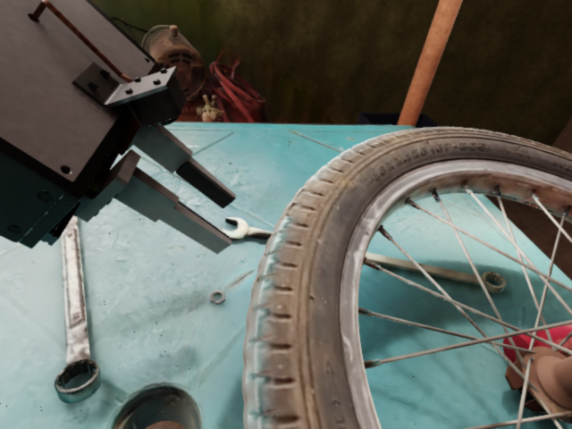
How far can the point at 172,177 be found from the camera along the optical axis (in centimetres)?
39.3

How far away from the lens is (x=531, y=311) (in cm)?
32.0

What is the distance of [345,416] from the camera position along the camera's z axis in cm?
14.8

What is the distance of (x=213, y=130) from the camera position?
19.22 inches

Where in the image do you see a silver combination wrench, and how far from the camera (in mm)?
[77, 358], 222 mm

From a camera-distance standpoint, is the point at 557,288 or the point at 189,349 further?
the point at 557,288

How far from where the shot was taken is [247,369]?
163 mm

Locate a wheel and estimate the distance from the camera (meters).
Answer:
(317, 268), 0.186 meters

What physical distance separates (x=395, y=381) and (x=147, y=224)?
24.3 cm

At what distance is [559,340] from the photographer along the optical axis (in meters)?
0.265

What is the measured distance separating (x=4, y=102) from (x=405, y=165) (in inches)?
9.12

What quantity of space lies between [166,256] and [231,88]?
97.7 cm

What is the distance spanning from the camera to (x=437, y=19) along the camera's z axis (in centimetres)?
111.4

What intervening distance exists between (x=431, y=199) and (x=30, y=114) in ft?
1.319

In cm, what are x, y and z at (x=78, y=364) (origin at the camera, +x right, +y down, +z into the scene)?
(-12.5, 9.0, 21.8)

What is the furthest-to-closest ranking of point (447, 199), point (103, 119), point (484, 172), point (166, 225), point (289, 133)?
point (289, 133) > point (447, 199) > point (166, 225) > point (484, 172) > point (103, 119)

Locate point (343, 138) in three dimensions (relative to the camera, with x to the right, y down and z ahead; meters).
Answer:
(0.084, -0.110, 0.527)

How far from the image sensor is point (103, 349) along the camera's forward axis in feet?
0.777

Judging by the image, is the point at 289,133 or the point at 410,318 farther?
the point at 289,133
